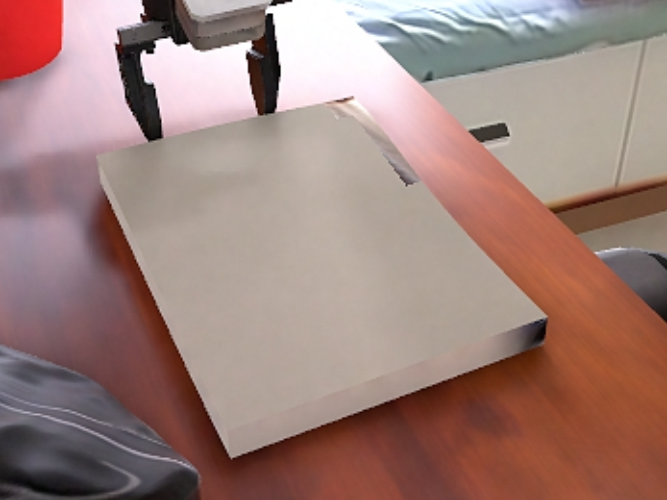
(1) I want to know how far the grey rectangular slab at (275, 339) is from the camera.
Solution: The camera depth at the grey rectangular slab at (275, 339) is 47.4 cm.
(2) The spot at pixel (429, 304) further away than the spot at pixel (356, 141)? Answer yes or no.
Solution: No.
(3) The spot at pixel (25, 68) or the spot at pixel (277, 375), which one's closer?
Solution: In this photo, of the spot at pixel (277, 375) and the spot at pixel (25, 68), the one closer to the camera is the spot at pixel (277, 375).
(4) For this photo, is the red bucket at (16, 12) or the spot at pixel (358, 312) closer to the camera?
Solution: Looking at the red bucket at (16, 12) and the spot at pixel (358, 312), the camera sits closer to the spot at pixel (358, 312).
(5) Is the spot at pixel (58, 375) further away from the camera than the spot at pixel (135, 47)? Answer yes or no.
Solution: No.
